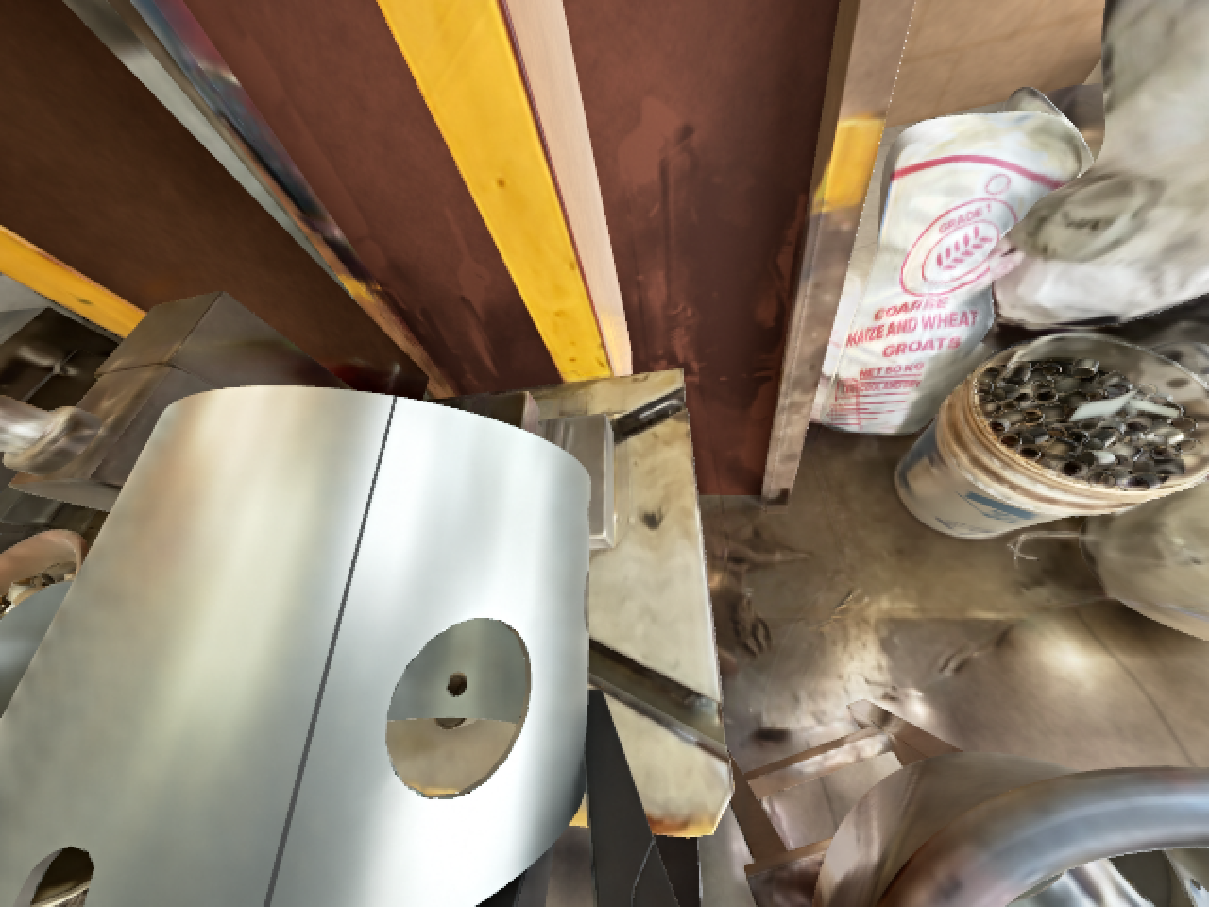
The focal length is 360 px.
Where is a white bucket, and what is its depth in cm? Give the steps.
Location: (1005, 494)
Edges: (1034, 338), (1067, 517)
Size in the image = √((1067 - 1034)² + (517 - 338)²) = 182 px
Real size ≈ 31.2 cm
Depth = focal length · real size / size in the image = 360 · 31.2 / 182 = 61.7 cm
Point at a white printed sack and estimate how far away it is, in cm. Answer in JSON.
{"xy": [1013, 161], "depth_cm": 52.2}
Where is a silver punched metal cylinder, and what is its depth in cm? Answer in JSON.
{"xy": [359, 550], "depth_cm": 5.4}
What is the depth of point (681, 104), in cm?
45.5
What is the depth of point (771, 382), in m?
0.72
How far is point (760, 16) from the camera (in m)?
0.40
